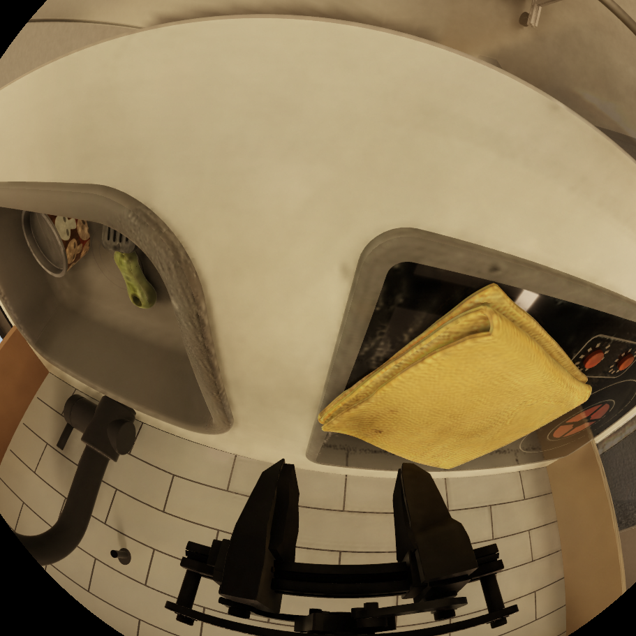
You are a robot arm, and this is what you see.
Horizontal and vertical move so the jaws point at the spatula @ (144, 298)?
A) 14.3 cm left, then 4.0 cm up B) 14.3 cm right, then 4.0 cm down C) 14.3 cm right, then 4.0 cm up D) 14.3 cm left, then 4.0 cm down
A
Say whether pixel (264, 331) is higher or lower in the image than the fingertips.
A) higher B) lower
A
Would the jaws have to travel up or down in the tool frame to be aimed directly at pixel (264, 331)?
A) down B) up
B
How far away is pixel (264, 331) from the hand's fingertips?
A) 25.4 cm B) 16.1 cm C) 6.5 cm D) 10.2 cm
C
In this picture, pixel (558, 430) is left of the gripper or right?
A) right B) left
A
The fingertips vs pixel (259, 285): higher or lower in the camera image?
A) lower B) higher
A
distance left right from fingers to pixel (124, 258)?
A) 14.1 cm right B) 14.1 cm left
B
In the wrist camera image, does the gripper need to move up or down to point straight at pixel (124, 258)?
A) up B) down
A
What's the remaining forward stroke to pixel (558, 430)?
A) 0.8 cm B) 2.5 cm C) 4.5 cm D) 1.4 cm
C
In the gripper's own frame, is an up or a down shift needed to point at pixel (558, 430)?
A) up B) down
B
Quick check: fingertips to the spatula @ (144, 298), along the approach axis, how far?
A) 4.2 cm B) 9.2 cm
B
